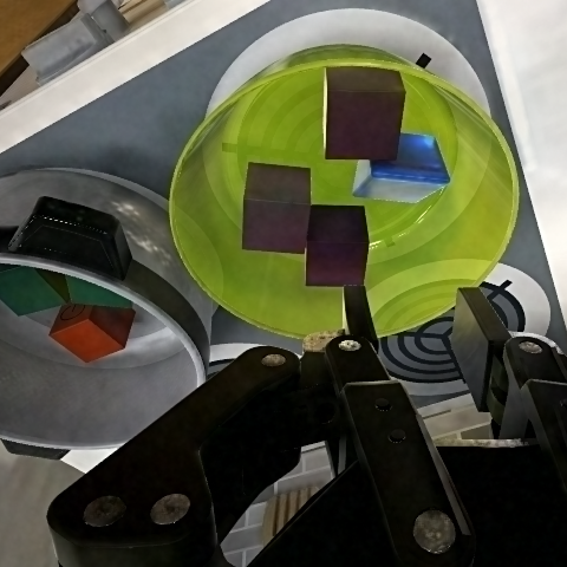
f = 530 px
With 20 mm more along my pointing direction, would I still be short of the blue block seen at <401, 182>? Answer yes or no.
Yes
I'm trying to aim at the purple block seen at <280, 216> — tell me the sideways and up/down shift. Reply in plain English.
To face the purple block seen at <280, 216> head-on, the hand should translate 43 mm to the left and 21 mm up.
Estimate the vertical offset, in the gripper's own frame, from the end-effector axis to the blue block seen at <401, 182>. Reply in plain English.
In the gripper frame, the vertical correction needed to align with the blue block seen at <401, 182> is 35 mm up.
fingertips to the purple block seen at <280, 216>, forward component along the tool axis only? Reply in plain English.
Moving straight along its axis, the tool tip reaches the level of the purple block seen at <280, 216> after 43 mm.
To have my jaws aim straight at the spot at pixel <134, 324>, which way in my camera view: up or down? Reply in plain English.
In the wrist camera frame, the gripper points at the spot at pixel <134, 324> by going down.
